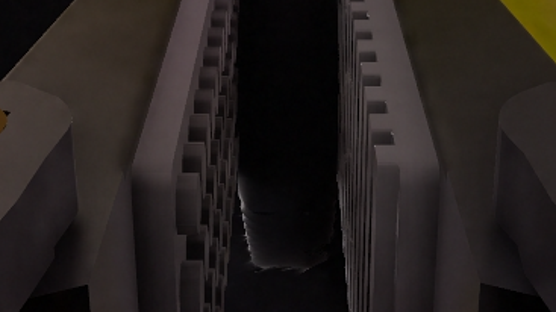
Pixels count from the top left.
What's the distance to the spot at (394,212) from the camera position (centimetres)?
approximately 5.7cm
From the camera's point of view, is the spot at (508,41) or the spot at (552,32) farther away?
the spot at (552,32)
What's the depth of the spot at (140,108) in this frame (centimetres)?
approximately 6.1cm
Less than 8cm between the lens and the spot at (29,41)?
no
